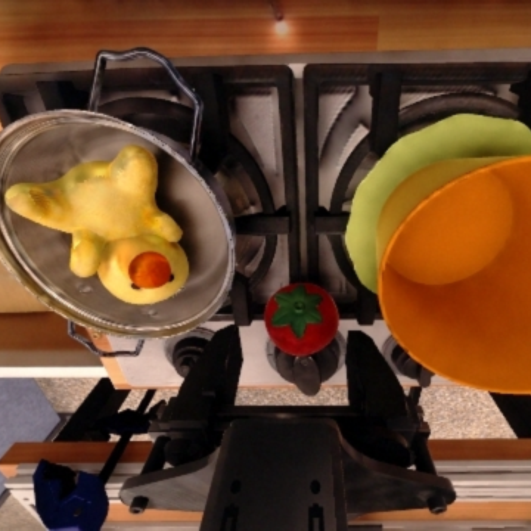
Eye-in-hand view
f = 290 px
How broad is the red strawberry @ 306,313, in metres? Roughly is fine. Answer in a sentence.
The red strawberry @ 306,313 is approximately 0.04 m in width.
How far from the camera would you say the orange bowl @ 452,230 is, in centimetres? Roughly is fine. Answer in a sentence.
The orange bowl @ 452,230 has a depth from the camera of 14 cm.
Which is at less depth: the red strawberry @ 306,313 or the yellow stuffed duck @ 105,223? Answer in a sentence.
Of the red strawberry @ 306,313 and the yellow stuffed duck @ 105,223, the shallower in depth is the yellow stuffed duck.
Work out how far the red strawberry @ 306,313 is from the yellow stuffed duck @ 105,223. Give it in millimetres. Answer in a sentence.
A straight line from the red strawberry @ 306,313 to the yellow stuffed duck @ 105,223 would be 95 mm long.
